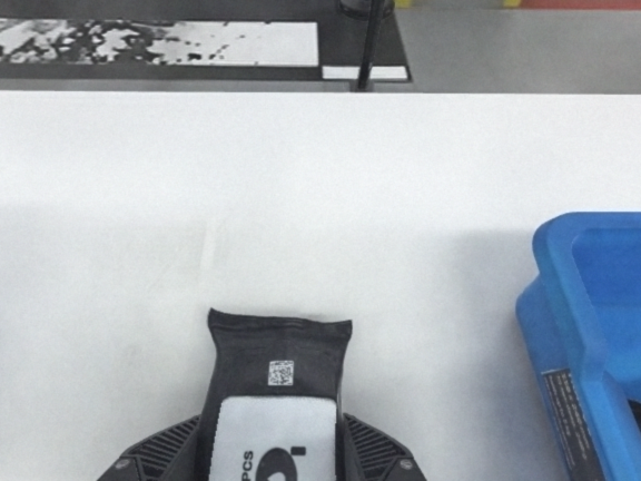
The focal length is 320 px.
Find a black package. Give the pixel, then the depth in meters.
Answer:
(302, 429), 0.147 meters

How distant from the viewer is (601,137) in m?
0.332

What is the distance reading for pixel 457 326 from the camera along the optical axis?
229mm

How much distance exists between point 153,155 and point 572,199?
37.5 centimetres

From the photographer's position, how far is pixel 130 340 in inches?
8.24

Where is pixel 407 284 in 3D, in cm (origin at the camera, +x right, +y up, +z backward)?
(6.3, -3.3, -24.2)

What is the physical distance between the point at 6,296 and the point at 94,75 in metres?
1.765

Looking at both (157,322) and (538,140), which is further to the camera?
(538,140)

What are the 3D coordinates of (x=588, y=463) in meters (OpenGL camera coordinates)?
(0.127, -0.107, -0.162)

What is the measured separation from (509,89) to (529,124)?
155.4 centimetres

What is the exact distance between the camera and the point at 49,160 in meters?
0.280

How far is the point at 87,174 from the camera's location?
275 millimetres

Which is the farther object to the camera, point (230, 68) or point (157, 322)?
point (230, 68)

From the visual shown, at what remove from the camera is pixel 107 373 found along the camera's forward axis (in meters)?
0.198

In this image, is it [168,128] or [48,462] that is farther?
[168,128]

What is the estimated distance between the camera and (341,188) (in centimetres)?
28.3

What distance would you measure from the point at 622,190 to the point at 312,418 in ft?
1.087

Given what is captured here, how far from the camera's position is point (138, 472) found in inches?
4.66
